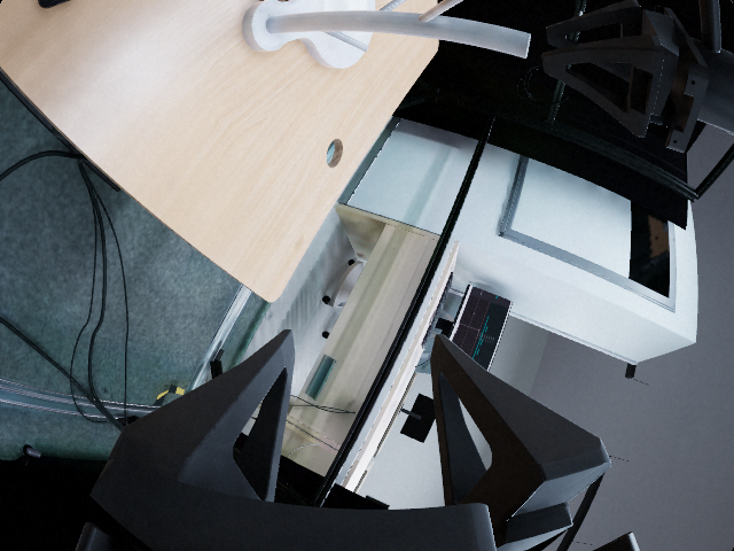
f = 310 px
From the lens, the white peg stand at (306, 22) is about 8 inches away.
Seen from the camera, point (352, 156) lies at a depth of 21 inches.
Weighing point (396, 191) against point (48, 338) for camera distance, the nearer is point (48, 338).
